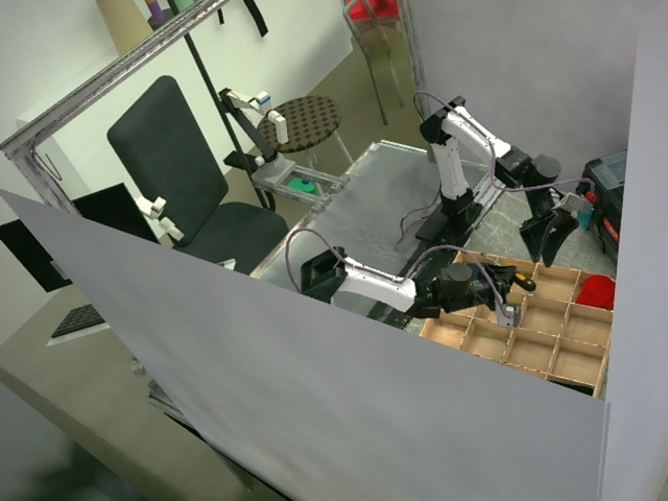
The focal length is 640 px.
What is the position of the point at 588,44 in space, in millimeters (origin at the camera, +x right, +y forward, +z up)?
(649, 1625, 527)

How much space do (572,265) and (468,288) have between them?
1.656 feet

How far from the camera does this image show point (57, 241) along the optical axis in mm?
1110

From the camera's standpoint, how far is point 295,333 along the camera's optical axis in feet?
2.666

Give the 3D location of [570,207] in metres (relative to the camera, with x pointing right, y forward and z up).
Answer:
(0.537, 1.444, 0.098)

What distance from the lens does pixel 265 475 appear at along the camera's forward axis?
5.095 feet

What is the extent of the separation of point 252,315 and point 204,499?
5.900ft

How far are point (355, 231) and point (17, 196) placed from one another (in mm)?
1187

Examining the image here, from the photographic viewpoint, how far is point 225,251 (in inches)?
102.25

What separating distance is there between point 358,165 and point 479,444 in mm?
1675

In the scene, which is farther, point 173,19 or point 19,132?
point 173,19

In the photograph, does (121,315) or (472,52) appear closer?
(121,315)

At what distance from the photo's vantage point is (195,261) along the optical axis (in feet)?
2.721

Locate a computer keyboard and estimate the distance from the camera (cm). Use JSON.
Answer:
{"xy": [72, 319], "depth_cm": 161.7}

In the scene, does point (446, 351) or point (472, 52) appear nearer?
point (446, 351)

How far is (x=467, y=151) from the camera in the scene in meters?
2.151

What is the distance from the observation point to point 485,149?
1.550 meters

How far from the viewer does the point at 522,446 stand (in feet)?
2.244
